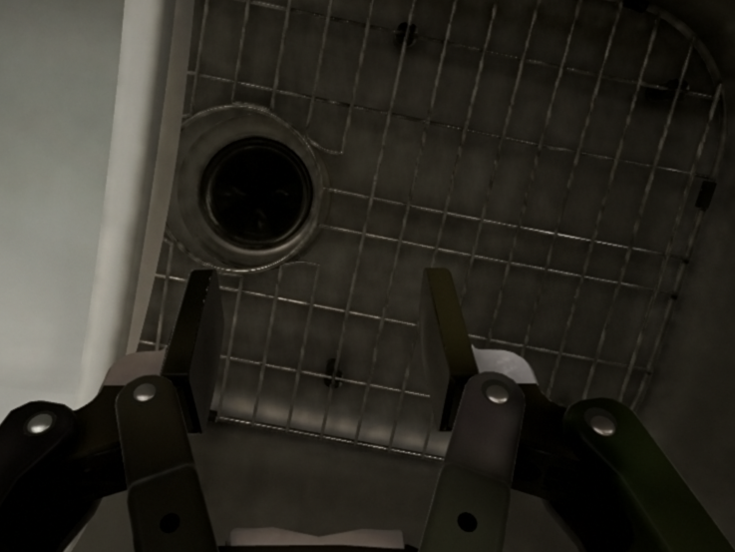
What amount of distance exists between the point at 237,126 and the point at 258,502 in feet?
0.868

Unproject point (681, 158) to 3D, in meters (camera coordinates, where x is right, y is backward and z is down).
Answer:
(0.233, -0.441, -0.089)

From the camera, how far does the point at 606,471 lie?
0.106 meters

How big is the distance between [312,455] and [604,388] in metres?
0.242

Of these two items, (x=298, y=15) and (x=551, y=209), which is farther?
(x=551, y=209)

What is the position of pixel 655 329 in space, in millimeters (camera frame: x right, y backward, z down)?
(223, -466, 41)

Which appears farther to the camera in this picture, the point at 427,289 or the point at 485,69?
the point at 485,69

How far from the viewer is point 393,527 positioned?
396 mm

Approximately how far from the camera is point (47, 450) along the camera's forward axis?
101 mm

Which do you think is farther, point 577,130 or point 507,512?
point 577,130

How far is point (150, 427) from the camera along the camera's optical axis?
0.346 feet

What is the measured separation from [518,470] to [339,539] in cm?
4.2

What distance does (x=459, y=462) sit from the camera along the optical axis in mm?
103

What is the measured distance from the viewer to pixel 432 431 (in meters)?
0.480

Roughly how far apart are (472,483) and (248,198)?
387mm

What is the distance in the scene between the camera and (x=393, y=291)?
45.4 centimetres

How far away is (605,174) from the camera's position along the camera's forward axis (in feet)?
1.446
